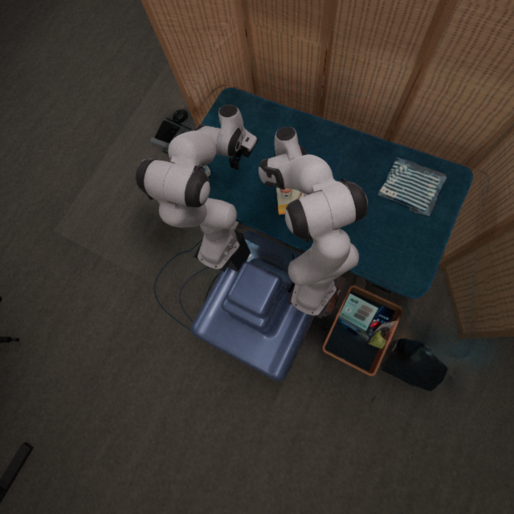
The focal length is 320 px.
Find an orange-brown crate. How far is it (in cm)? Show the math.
Pixel: (354, 348)
Endpoints: (347, 364), (378, 296)
Apparent span = √((378 - 347)² + (364 - 296)²) = 75 px
Real span ≈ 42.1 cm
Distance = focal length × real span / apparent span = 320 × 42.1 / 75 = 179.6 cm
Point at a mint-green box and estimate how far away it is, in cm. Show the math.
Pixel: (361, 312)
Endpoints: (343, 305), (371, 320)
Apparent span = √((371 - 343)² + (320 - 305)²) = 32 px
Real span ≈ 16.8 cm
Distance = focal length × real span / apparent span = 320 × 16.8 / 32 = 168.0 cm
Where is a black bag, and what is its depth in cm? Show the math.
Pixel: (400, 355)
Endpoints: (406, 382), (425, 345)
Apparent span = √((425 - 406)² + (382 - 345)²) = 42 px
Real span ≈ 23.6 cm
Distance = focal length × real span / apparent span = 320 × 23.6 / 42 = 179.8 cm
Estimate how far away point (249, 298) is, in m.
1.45
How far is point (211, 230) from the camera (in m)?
1.29
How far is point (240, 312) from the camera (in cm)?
151.6
